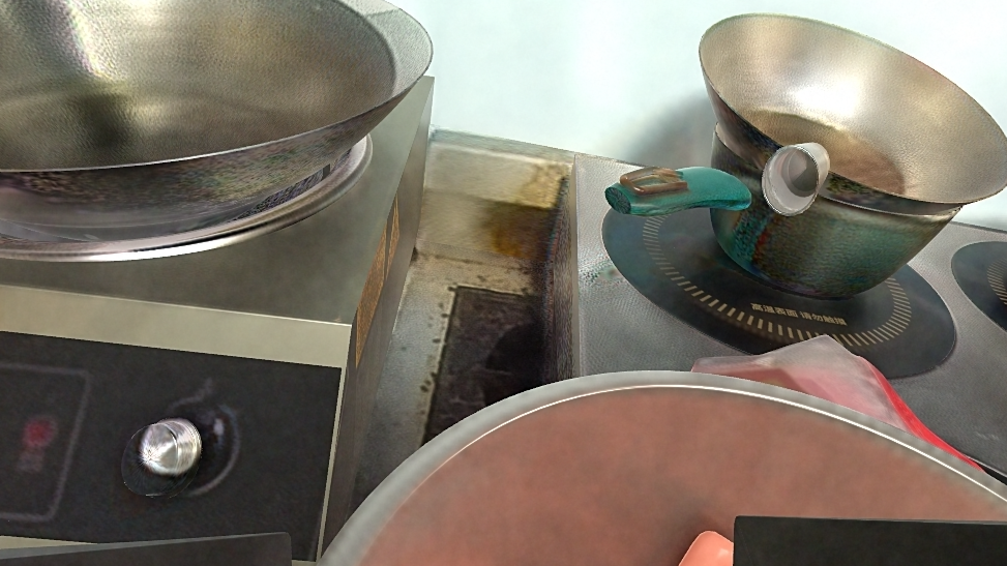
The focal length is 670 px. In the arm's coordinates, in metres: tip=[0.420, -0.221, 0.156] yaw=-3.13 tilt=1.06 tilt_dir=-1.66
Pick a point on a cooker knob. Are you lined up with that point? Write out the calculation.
Cooker knob: pixel (164, 465)
Where the gripper would land if lowered vertically: below the picture
Offset right in the picture ≈ -0.152 m
Offset up in the picture ≈ 0.157 m
Picture right, in the arm's axes = (cos(yaw), sin(yaw)) = (cos(-3.13), sin(-3.13)) = (-1.000, -0.012)
Picture up, in the arm's axes = (-sin(yaw), cos(yaw)) = (0.012, -1.000)
Move = offset right · picture right + offset up · picture up = -0.152 · (-1.000, -0.012) + 0.157 · (0.012, -1.000) = (0.154, -0.155) m
Goal = tip + move = (0.420, -0.221) + (0.154, -0.155) = (0.574, -0.376) m
Distance to move = √(0.154² + (-0.155)²) = 0.218 m
Lined up (within 0.02 m)? 0.218 ≥ 0.02, so no
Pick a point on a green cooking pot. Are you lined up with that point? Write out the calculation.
Green cooking pot: pixel (839, 260)
Where the gripper would land if lowered vertically: below the picture
Offset right in the picture ≈ 0.246 m
Offset up in the picture ≈ 0.340 m
Picture right, in the arm's axes = (cos(yaw), sin(yaw)) = (cos(-3.13), sin(-3.13)) = (-1.000, -0.012)
Picture up, in the arm's axes = (-sin(yaw), cos(yaw)) = (0.012, -1.000)
Move = offset right · picture right + offset up · picture up = 0.246 · (-1.000, -0.012) + 0.340 · (0.012, -1.000) = (-0.242, -0.343) m
Goal = tip + move = (0.420, -0.221) + (-0.242, -0.343) = (0.178, -0.564) m
Distance to move = √((-0.242)² + (-0.343)²) = 0.420 m
Lined up (within 0.02 m)? 0.420 ≥ 0.02, so no
